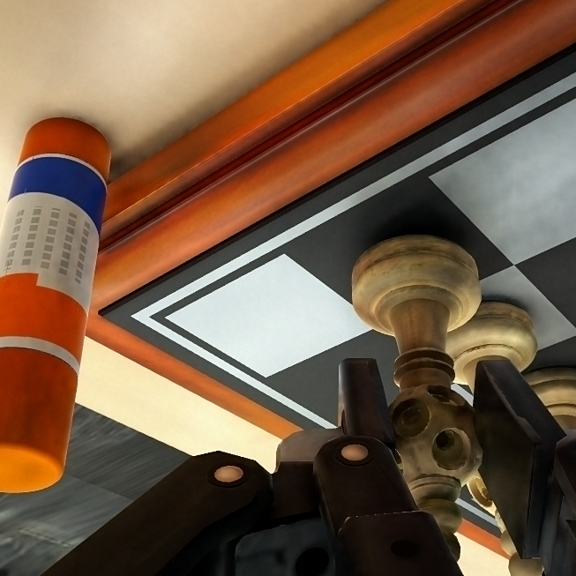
**which direction should the robot hand go, and how much, to face the standing orange glue stick seen at (58, 244) straight on
Answer in a sentence.**
To point right at the standing orange glue stick seen at (58, 244), I need to shift 2.8 inches left and 1.2 inches up.

**How much farther forward along the tool axis is the standing orange glue stick seen at (58, 244) than the fingertips? Answer in a sentence.**
Looking down the gripper's axis, the fingertips are behind the standing orange glue stick seen at (58, 244) by 0.4 inches.

